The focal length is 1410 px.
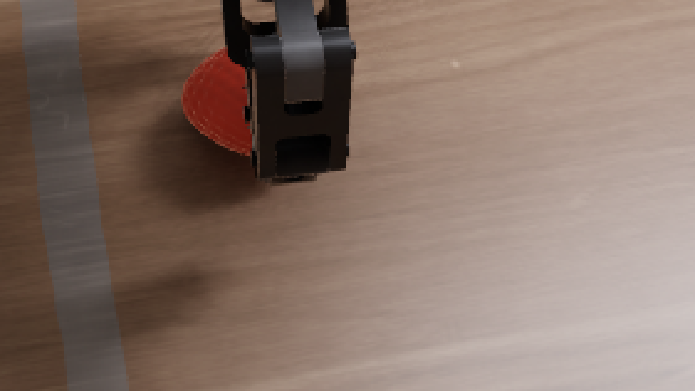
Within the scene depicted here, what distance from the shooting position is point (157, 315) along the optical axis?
46.7cm

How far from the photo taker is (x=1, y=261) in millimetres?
474

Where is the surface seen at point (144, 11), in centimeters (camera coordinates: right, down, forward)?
(-7.5, -6.9, 52.4)

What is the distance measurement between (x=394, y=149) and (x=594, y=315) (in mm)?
91

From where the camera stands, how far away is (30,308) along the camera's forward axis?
0.47 meters

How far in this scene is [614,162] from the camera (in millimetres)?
502

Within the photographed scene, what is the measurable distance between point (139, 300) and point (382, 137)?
0.10 meters

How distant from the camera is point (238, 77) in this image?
463 mm

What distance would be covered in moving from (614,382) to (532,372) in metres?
0.03

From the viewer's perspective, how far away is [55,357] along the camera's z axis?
45.9 cm

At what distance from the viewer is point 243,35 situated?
38.5cm

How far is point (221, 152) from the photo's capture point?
1.630 ft

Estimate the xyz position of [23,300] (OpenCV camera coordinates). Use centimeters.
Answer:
(-10.6, 3.4, 46.8)

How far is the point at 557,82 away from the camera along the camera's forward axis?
1.695 feet

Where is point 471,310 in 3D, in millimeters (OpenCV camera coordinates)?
(41, 38, 472)
